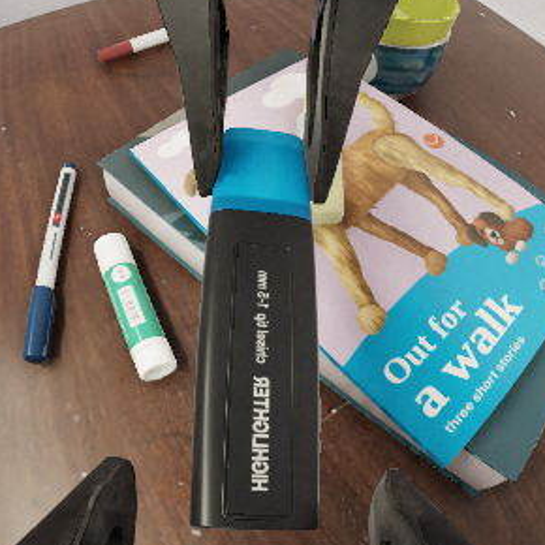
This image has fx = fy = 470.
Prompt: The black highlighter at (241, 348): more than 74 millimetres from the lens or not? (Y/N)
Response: Y

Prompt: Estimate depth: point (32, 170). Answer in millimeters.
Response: approximately 296 millimetres

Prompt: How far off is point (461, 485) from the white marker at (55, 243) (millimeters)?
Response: approximately 253 millimetres

